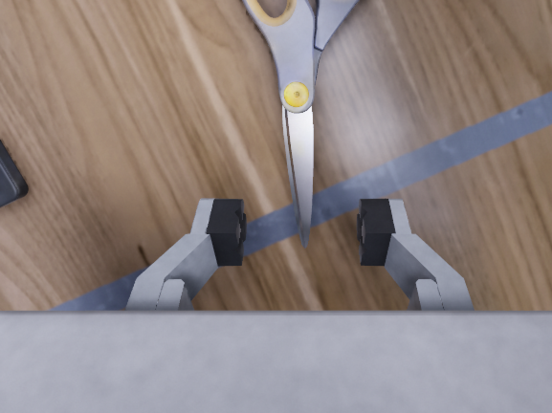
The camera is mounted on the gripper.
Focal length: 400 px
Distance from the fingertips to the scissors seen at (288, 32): 11.5 cm.
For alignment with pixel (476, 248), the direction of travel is right.
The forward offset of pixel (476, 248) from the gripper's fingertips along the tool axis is 5.5 cm.
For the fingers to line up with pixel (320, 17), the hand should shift 1.0 cm right.
